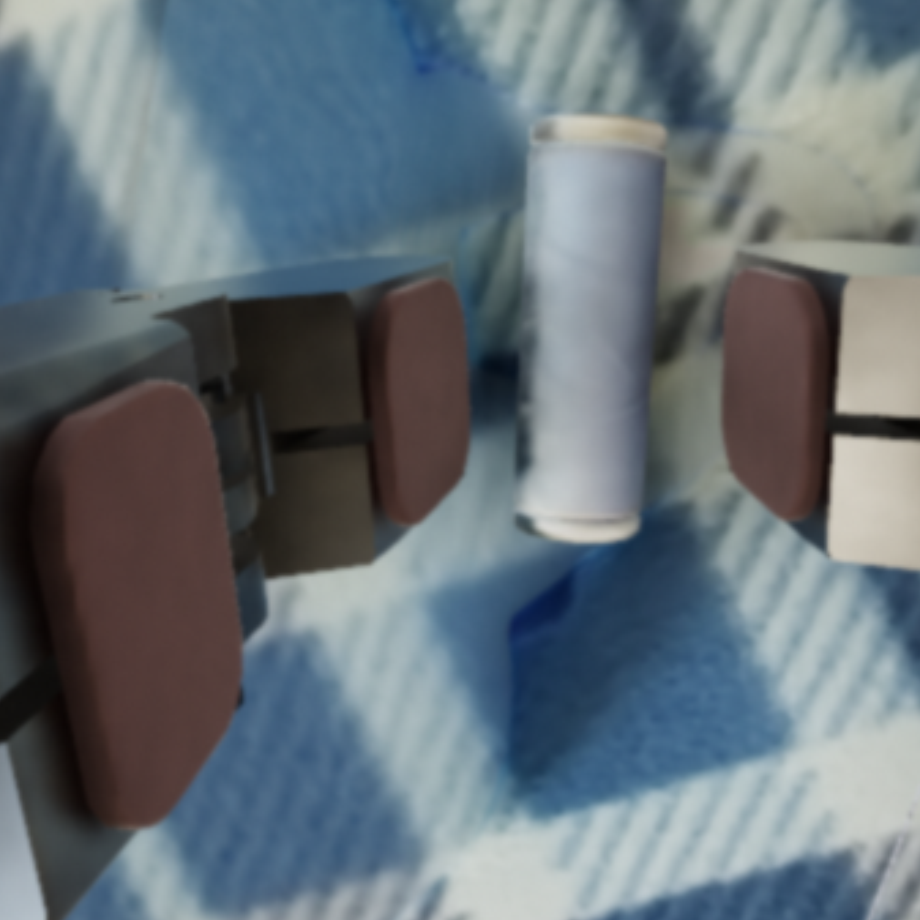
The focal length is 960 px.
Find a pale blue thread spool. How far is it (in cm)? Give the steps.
Location: (580, 356)
Opposite edges: (578, 542), (599, 115)
Apparent span = sqrt((599 - 578)^2 + (542 - 115)^2) = 428 px
Physical span: about 6.3 cm
Distance = focal length * physical span / apparent span = 960 * 6.3 / 428 = 14.1 cm
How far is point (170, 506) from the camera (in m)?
0.07
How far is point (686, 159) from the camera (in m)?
0.16
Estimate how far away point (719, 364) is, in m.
0.16
